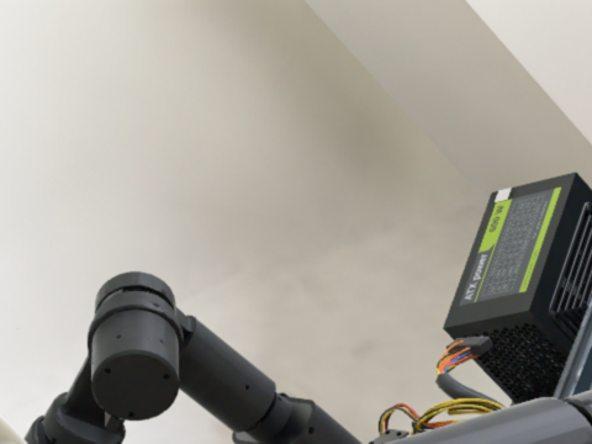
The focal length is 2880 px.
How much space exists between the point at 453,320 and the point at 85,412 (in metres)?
0.417

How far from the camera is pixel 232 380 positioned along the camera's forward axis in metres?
2.045

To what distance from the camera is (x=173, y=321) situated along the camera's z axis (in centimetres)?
198.9

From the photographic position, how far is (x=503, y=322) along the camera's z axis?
230.0 cm

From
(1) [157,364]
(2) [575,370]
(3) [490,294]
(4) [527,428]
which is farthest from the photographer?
(3) [490,294]

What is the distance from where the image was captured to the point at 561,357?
234.1 cm

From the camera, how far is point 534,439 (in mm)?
1371

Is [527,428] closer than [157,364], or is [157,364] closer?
[527,428]

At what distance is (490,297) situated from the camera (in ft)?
7.612

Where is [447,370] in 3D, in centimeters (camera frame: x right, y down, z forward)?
(11.8, 11.6, 225.2)

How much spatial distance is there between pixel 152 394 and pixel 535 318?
0.435 meters

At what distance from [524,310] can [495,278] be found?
0.062 m

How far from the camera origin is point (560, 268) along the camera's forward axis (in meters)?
2.318

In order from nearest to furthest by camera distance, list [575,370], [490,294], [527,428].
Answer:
1. [527,428]
2. [575,370]
3. [490,294]

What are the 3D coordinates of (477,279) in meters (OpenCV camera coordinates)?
(0.148, 0.047, 2.348)

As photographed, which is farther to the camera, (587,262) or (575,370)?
(587,262)

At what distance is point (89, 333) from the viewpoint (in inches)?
78.41

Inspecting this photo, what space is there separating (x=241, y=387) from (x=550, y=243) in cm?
37.6

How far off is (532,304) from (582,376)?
0.120 m

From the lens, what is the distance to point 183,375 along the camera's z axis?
6.678 feet

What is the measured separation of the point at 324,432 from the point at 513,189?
1.376ft

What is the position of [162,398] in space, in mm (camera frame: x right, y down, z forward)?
(-91, 121, 1961)

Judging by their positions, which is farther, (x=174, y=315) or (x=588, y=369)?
(x=588, y=369)
